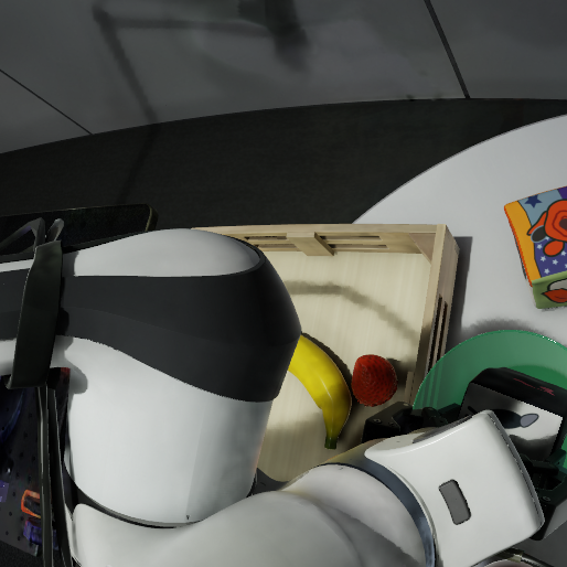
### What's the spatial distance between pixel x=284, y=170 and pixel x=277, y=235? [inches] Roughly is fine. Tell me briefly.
Best guess: 42 inches.

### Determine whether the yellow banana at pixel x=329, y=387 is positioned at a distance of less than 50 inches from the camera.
yes

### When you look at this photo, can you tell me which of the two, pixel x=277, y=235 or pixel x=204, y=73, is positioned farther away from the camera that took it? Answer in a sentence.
The farther one is pixel x=204, y=73.

